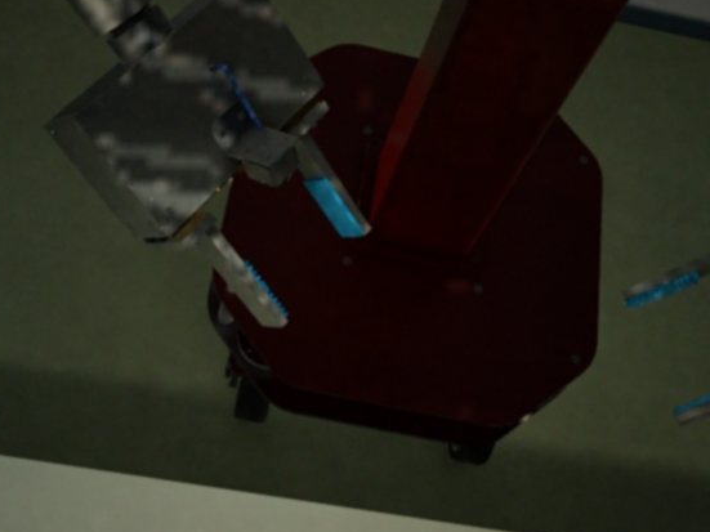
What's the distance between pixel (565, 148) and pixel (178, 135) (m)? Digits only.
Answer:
1.0
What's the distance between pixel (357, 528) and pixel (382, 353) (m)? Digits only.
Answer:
0.6
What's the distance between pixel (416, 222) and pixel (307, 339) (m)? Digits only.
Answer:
0.2
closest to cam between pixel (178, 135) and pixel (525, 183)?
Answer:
pixel (178, 135)
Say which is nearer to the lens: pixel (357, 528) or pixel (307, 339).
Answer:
pixel (357, 528)
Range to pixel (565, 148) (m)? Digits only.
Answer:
1.5
